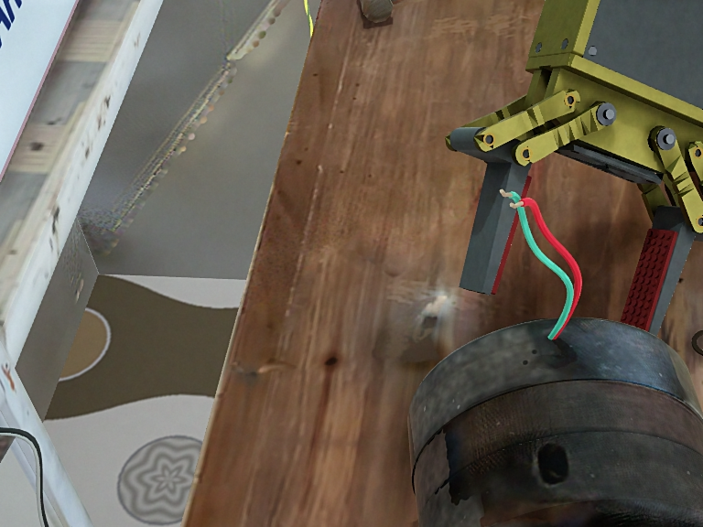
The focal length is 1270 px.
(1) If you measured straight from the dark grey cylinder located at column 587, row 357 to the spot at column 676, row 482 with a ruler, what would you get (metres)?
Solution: approximately 0.062 m
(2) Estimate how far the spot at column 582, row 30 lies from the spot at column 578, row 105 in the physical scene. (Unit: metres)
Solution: approximately 0.034 m
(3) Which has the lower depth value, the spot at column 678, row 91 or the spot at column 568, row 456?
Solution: the spot at column 568, row 456
